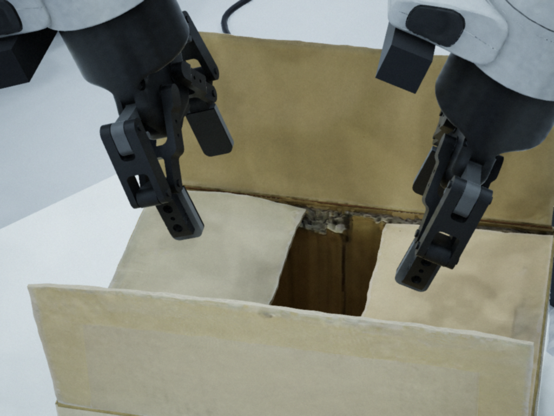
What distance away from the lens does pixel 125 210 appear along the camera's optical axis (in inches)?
54.94

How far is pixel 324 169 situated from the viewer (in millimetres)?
1135

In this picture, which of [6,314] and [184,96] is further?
[6,314]

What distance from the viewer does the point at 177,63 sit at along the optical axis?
98.6cm

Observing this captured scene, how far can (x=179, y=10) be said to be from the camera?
0.954m

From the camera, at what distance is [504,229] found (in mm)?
1113

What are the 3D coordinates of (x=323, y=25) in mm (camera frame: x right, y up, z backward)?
(84, 326, -2724)

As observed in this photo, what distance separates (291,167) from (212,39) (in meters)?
0.112

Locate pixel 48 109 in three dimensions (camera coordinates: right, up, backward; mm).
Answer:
(-385, 165, -2560)

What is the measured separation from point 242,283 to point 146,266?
0.241 feet

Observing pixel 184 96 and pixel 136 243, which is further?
pixel 136 243

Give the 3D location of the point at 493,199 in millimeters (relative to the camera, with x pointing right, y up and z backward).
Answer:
(159, 7, -1113)

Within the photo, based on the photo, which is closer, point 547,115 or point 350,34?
point 547,115

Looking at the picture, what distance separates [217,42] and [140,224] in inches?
5.79

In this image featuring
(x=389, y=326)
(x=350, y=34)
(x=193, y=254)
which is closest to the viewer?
(x=389, y=326)

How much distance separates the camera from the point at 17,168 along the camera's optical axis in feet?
7.996

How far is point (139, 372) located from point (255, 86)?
0.277 metres

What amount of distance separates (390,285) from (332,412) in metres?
0.168

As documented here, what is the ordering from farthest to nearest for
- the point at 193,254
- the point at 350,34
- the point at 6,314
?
the point at 350,34
the point at 6,314
the point at 193,254

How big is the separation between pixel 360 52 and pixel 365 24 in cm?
162.7

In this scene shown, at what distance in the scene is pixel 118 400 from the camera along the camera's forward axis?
3.187 feet

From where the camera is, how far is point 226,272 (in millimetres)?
1077

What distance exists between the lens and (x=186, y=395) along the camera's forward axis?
95.2cm
